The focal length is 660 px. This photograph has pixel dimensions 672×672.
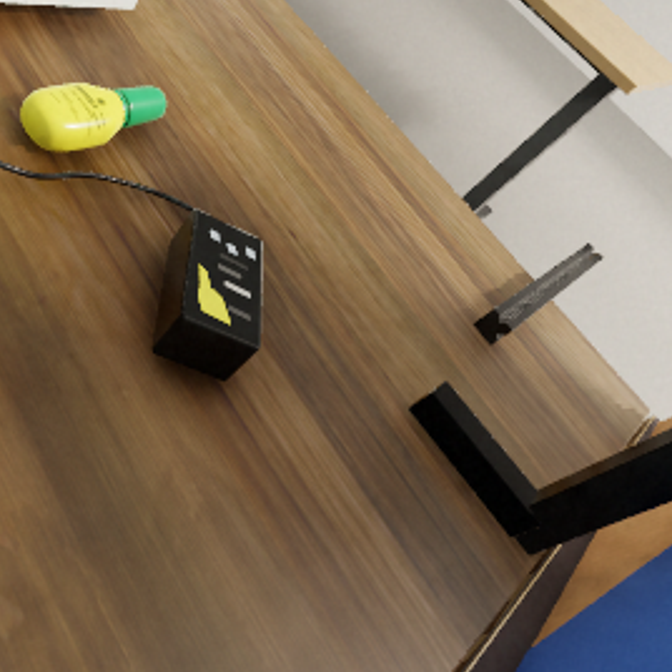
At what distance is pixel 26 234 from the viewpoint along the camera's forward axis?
0.958 feet

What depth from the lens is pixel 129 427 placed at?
27.5 centimetres

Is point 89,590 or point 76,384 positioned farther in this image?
point 76,384

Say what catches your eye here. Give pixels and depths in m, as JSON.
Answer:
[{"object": "adapter", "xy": [209, 319], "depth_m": 0.293}, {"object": "yellow bottle", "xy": [86, 121], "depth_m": 0.327}]

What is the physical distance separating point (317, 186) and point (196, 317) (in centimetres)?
22.6

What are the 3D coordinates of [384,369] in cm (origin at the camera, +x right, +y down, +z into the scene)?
(2.4, 1.8, 41.2)

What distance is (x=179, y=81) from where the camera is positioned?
1.481ft

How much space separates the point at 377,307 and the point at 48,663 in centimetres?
29.2

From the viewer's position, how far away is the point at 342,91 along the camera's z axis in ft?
2.007

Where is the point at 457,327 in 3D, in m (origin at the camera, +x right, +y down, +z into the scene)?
(0.078, -0.009, 0.493)

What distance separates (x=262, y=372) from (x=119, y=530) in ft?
0.392

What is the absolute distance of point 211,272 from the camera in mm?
312

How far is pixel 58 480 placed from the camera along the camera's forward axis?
242 millimetres

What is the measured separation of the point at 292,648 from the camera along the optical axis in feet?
0.894

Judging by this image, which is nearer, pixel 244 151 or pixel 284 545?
pixel 284 545

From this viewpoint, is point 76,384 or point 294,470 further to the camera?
point 294,470

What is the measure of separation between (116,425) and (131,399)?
0.60 inches

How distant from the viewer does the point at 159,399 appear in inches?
11.52
